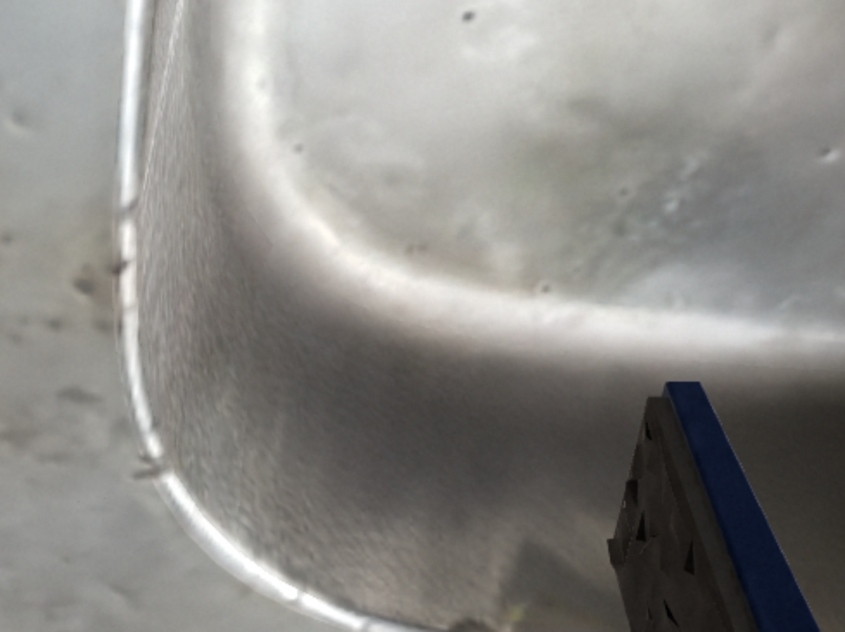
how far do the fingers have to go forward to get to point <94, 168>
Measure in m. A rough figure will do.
0.08 m
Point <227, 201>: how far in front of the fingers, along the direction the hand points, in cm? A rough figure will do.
18 cm
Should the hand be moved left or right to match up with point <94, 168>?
left
